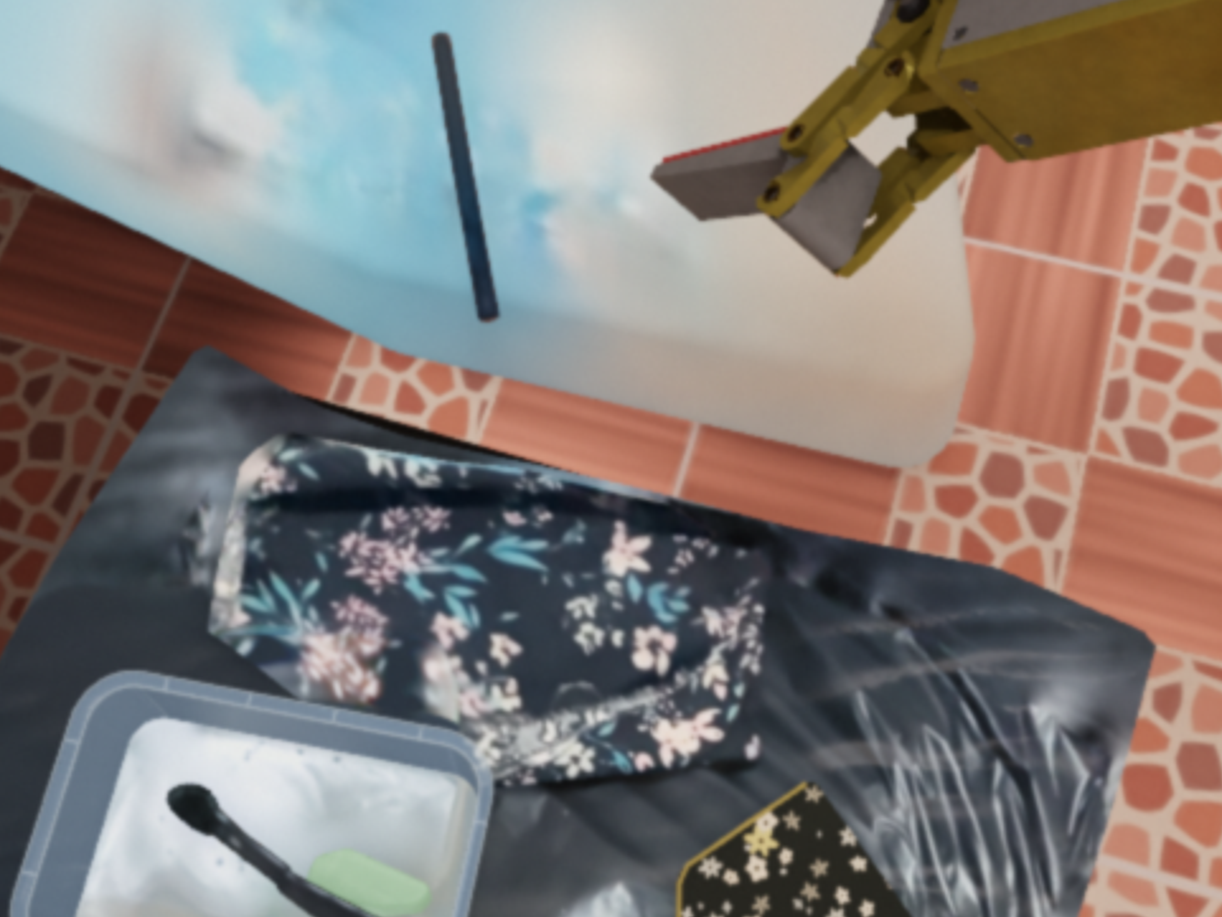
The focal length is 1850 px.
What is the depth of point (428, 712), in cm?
88.0
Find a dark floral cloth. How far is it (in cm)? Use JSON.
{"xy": [466, 636], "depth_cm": 89.5}
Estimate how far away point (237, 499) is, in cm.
91.6
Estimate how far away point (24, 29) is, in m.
1.41
